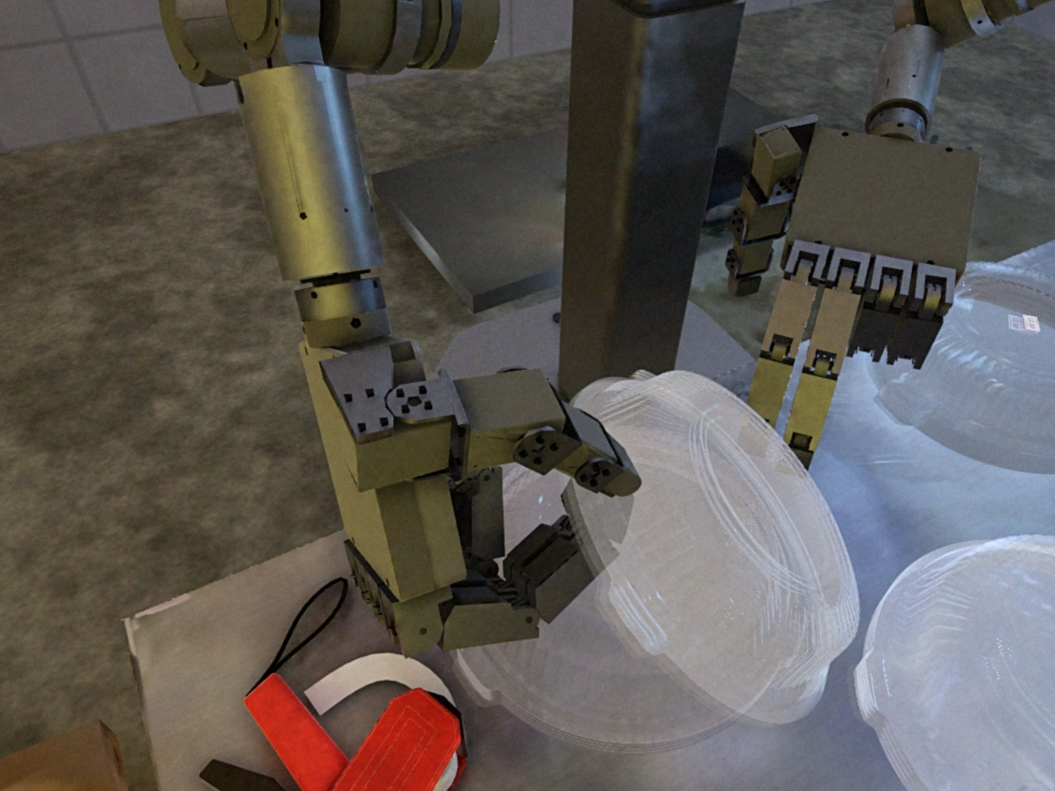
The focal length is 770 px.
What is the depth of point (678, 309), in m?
1.098
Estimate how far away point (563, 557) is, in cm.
40.8
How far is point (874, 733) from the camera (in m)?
0.492
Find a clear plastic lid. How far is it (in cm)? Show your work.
Location: (792, 576)
Opposite edges: (662, 373), (776, 723)
Size in the image = √((776 - 662)² + (723 - 373)²) = 368 px
True size ≈ 21.0 cm
Depth = focal length · true size / size in the image = 770 · 21.0 / 368 = 43.9 cm
